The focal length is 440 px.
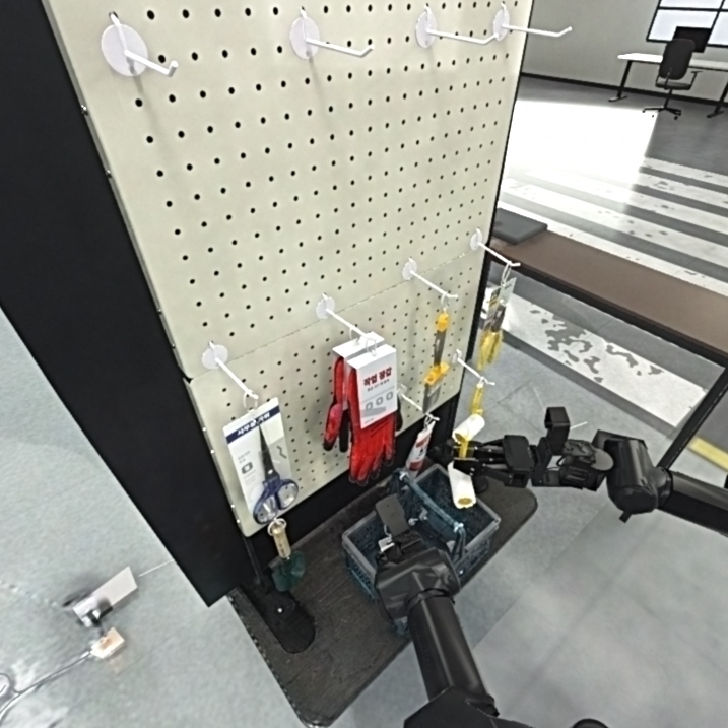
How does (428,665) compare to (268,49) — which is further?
(428,665)

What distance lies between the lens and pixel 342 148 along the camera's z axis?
53.8 centimetres

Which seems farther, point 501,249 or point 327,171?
point 501,249

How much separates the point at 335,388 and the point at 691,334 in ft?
4.290

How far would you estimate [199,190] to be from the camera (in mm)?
454

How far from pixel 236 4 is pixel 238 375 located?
0.400m

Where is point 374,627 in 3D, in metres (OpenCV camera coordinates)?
(0.022, 0.567, 0.943)

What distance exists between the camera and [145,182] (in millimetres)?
418

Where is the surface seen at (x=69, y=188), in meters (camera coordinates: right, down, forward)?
(-0.285, -0.170, 0.435)

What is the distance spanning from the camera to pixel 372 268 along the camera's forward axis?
677 mm

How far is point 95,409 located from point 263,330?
230 mm

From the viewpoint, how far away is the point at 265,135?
46.9 cm

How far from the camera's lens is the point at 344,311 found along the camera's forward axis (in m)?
0.685

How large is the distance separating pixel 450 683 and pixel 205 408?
466 mm

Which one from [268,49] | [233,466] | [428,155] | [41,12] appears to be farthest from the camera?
[233,466]

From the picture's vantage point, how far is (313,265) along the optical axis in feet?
1.965

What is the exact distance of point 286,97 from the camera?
0.464 metres
